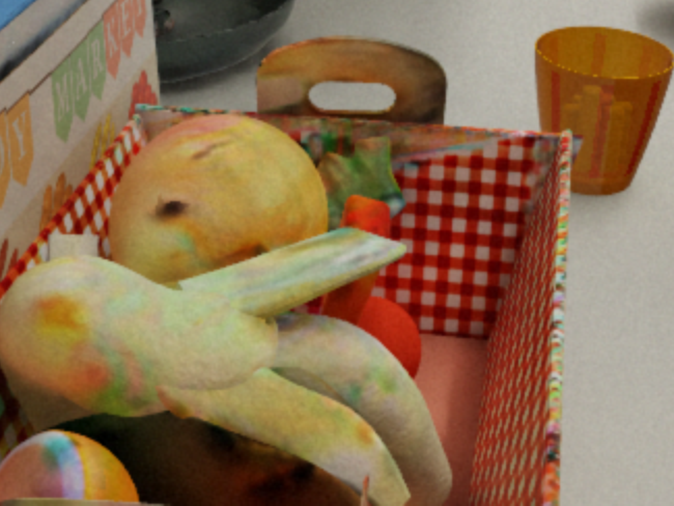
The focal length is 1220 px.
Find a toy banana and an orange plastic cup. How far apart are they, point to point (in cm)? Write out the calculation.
Toy banana: pixel (347, 380), depth: about 39.1 cm
Orange plastic cup: pixel (610, 67), depth: about 72.3 cm
Difference in the image plane: about 17.2 cm
Depth difference = 72.3 - 39.1 = 33.2 cm
Straight-line distance = sqrt(difference in the image plane^2 + depth difference^2) = sqrt(17.2^2 + 33.2^2) = 37.4 cm
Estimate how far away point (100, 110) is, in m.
0.483
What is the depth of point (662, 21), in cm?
97.6
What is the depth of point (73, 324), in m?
0.358
